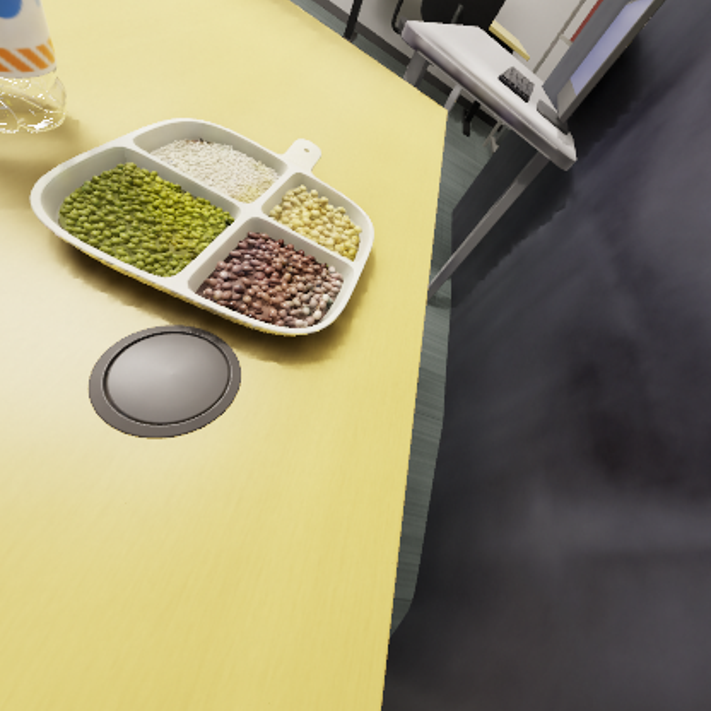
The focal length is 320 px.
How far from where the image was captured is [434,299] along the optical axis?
1432 mm

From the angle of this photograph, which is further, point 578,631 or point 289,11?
point 289,11

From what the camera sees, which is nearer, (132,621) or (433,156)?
(132,621)

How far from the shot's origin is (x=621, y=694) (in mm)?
297

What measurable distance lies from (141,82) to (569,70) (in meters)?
1.661

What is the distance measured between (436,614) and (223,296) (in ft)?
2.716

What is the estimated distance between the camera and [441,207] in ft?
6.176

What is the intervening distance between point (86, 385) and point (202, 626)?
0.107 meters

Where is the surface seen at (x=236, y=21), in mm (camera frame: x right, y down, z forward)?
(-130, -415, 392)

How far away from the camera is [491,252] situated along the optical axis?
1241mm

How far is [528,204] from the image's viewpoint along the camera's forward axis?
3.532 ft

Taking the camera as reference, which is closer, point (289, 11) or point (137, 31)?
point (137, 31)

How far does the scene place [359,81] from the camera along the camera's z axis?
17.76 inches

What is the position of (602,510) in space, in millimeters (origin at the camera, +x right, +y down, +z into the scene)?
(386, 227, 442)

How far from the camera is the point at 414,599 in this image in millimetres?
845

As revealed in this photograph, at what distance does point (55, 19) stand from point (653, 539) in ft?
2.557

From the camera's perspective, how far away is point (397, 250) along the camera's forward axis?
0.286 m

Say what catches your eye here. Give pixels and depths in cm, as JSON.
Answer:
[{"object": "white divided plate", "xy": [298, 170], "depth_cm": 25.9}]
